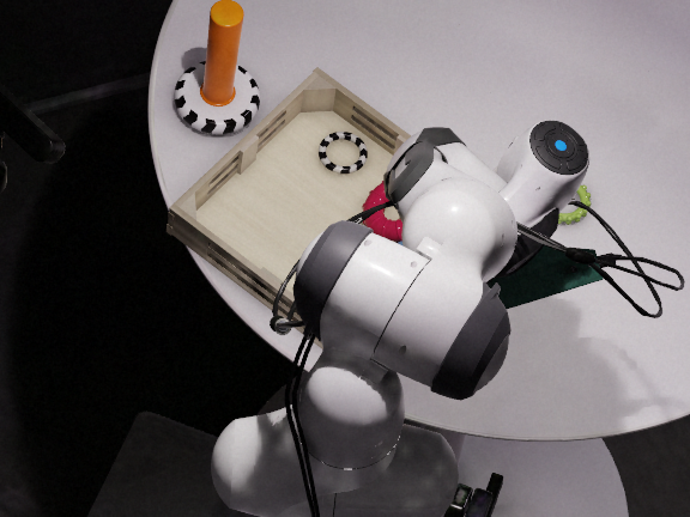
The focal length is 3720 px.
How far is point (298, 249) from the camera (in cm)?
448.2
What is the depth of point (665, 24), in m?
4.702
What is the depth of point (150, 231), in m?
5.754
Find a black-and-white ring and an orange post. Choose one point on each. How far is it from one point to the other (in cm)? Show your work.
Black-and-white ring: at (336, 168), depth ≈ 453.7 cm
Orange post: at (219, 90), depth ≈ 453.4 cm
Gap in the image plane ≈ 17.0 cm
Depth gap = 453.7 − 453.4 = 0.3 cm
Straight-line distance = √(gap in the image plane² + depth gap²) = √(17.0² + 0.3²) = 17.0 cm
